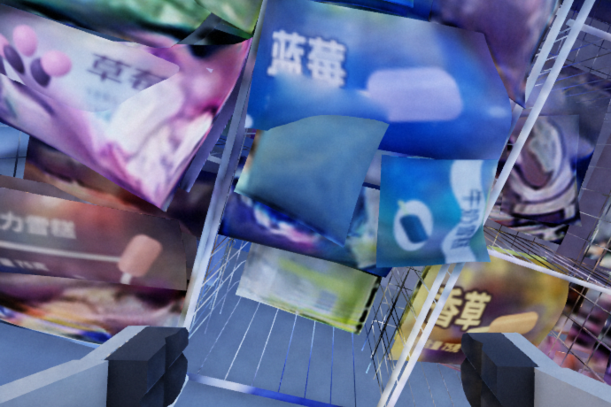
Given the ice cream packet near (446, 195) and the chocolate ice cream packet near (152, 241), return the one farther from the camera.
the chocolate ice cream packet
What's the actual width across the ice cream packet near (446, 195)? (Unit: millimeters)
about 66 millimetres
